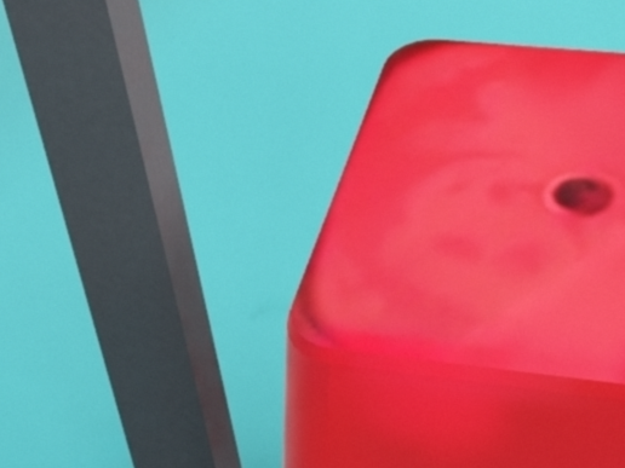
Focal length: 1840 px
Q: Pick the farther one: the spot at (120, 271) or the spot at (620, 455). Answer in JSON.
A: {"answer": "spot at (120, 271)"}
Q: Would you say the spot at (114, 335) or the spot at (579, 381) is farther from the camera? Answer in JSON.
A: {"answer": "spot at (114, 335)"}
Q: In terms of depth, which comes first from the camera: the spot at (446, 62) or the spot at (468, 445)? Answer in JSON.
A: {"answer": "spot at (468, 445)"}
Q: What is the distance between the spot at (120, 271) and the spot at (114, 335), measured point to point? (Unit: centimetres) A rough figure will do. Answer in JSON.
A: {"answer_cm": 6}
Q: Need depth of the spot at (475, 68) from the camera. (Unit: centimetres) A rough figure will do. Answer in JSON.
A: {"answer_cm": 104}
